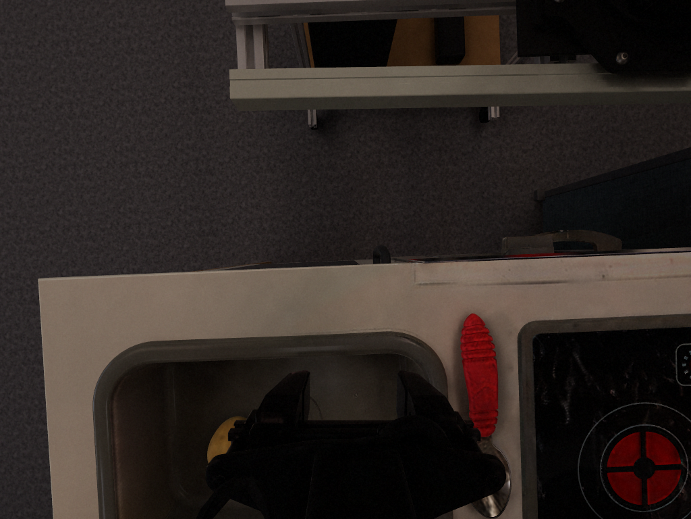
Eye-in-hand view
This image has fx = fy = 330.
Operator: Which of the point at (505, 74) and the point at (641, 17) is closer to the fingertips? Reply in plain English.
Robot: It would be the point at (505, 74).
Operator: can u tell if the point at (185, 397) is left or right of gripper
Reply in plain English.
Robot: The point at (185, 397)? left.
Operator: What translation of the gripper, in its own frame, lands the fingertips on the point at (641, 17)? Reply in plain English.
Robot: It's 178 millimeters right, 220 millimeters up and 28 millimeters forward in the gripper's frame.
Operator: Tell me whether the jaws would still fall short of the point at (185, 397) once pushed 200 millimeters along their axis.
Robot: No
